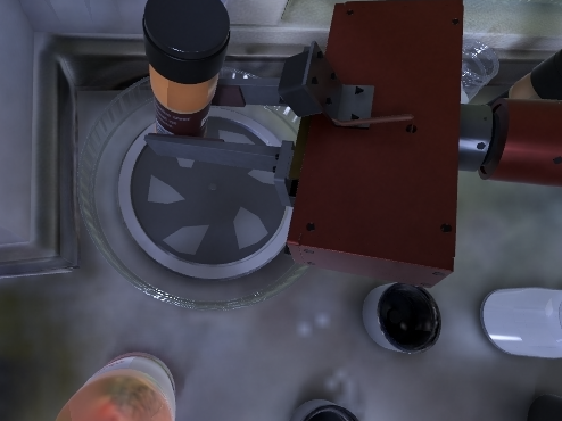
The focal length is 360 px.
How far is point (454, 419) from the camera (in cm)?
28.8
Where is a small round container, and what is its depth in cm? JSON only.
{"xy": [393, 328], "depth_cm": 29.6}
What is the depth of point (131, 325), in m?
0.263
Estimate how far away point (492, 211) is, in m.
0.357
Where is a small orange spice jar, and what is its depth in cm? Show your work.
Position in the image: (198, 27)
Opposite edges: (144, 21), (229, 21)
Apparent size = 229 − 144 = 85 px
Real size ≈ 3.9 cm
Distance = focal length × real size / apparent size = 360 × 3.9 / 85 = 16.5 cm
